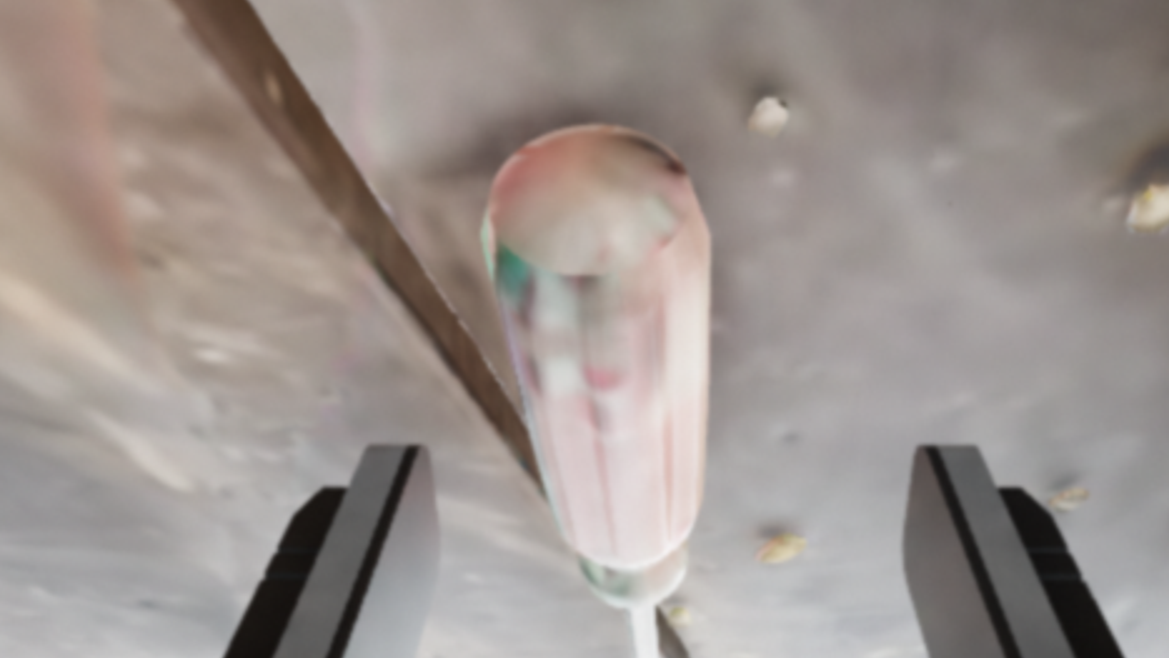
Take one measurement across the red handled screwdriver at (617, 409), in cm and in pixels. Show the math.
Actual size ≈ 2.2 cm
Edge pixels: (528, 431), (708, 388)
Size in pixels = √((708 - 528)² + (431 - 388)²) = 185 px
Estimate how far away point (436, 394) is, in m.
0.156
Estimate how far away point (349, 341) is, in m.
0.145
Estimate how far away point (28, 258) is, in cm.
13.0
